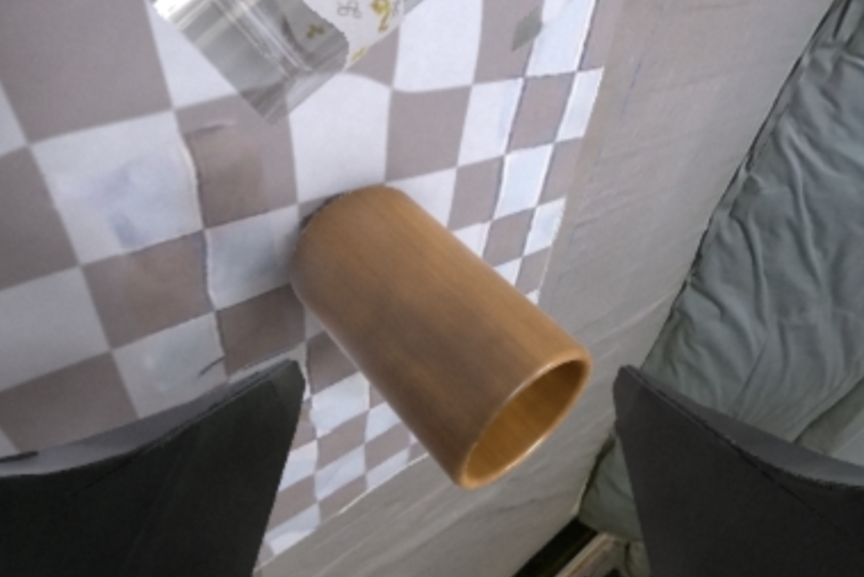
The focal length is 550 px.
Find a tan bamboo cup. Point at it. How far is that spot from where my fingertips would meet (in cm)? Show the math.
Where the fingertips would meet: pixel (458, 357), depth: about 14.4 cm
Tan bamboo cup: pixel (454, 393), depth: about 18.4 cm
Ahead = object depth - fingertip depth = 18.4 - 14.4 = 4.0 cm
Right of the fingertips: about -0.4 cm
Down from the fingertips: about 1.4 cm
Straight-line distance = sqrt(ahead^2 + right^2 + down^2) = sqrt(4.0^2 + (-0.4)^2 + 1.4^2) = 4.3 cm
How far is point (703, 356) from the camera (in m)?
1.035
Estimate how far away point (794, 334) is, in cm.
98.6
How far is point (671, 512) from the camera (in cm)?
11.2
